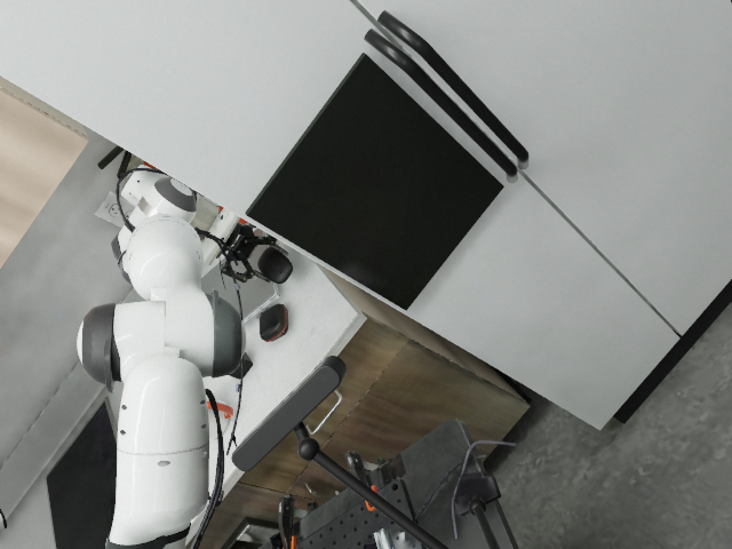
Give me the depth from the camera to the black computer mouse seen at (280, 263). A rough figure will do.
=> 1.4 m
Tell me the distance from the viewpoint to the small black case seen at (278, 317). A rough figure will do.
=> 1.4 m
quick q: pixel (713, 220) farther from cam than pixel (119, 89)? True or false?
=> true
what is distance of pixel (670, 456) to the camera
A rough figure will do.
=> 1.6 m
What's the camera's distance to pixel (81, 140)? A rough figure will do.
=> 1.1 m
